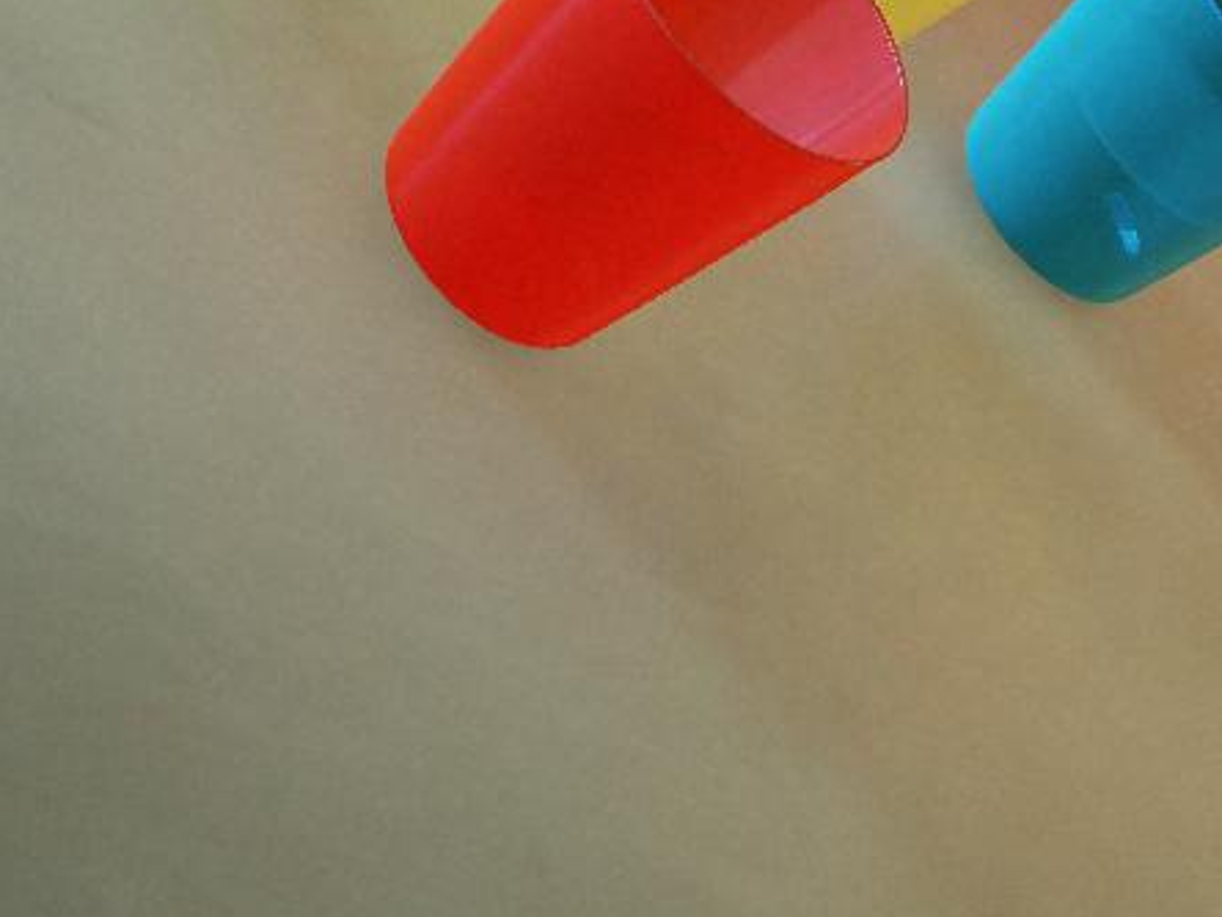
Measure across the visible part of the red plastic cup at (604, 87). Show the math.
True span: about 6.8 cm
Endpoints: (501, 0), (771, 228)
Apparent span = sqrt((771 - 501)^2 + (228 - 0)^2) = 353 px
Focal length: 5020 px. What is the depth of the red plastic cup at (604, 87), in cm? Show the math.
Distance from the camera = focal length * true span / apparent span = 5020 * 6.8 / 353 = 96.7 cm
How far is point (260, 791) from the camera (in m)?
0.860
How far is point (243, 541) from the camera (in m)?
0.899
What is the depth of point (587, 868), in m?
0.912
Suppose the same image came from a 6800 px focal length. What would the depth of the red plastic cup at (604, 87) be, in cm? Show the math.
Distance from the camera = focal length * true span / apparent span = 6800 * 6.8 / 353 = 131.0 cm
